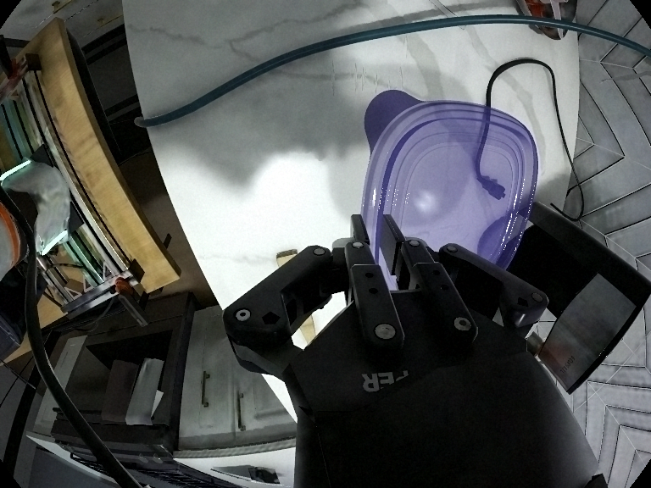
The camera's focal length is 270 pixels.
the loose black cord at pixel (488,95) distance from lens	245 mm.
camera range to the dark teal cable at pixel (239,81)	170 mm.
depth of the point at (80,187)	326 mm.
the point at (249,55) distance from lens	187 mm.
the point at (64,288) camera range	388 mm.
